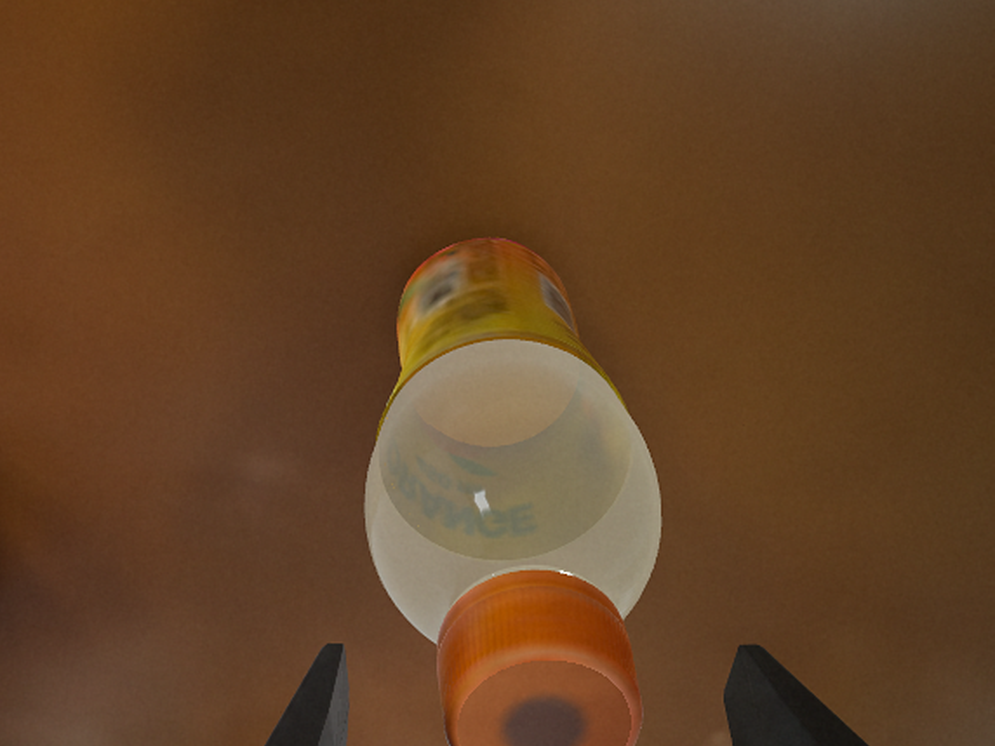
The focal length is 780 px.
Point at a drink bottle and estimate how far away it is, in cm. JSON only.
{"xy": [477, 468], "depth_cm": 14.4}
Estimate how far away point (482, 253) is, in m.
0.261
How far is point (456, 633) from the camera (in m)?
0.123
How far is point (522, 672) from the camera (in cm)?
11.3
